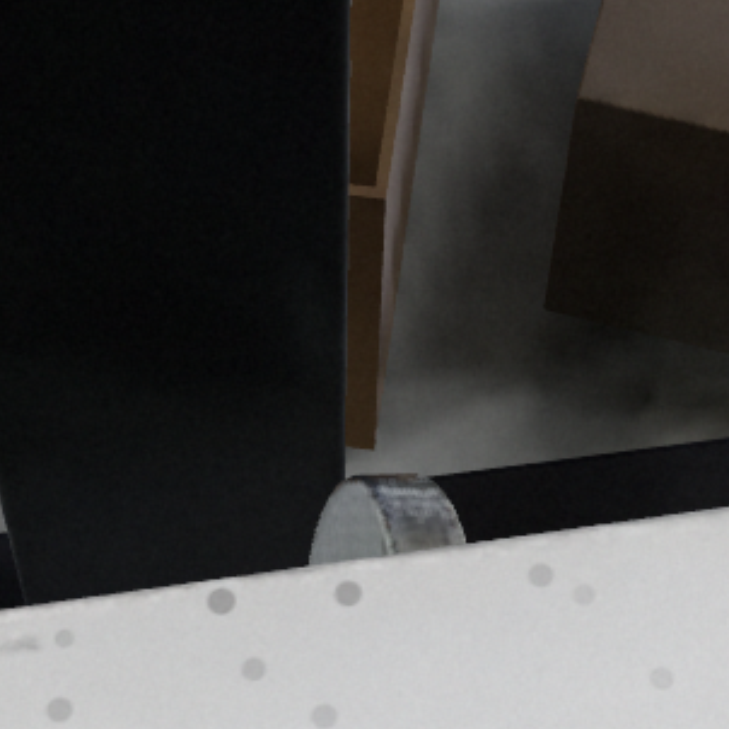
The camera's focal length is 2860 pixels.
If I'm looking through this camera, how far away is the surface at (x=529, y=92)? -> 103.2 centimeters
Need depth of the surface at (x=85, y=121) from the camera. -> 57.2 centimeters
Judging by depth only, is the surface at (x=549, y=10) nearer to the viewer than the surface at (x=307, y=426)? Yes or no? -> no
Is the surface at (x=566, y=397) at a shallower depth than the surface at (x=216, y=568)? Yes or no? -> no
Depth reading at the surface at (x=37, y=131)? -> 57.2 centimeters
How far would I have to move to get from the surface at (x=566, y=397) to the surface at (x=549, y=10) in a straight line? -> 15.7 centimeters
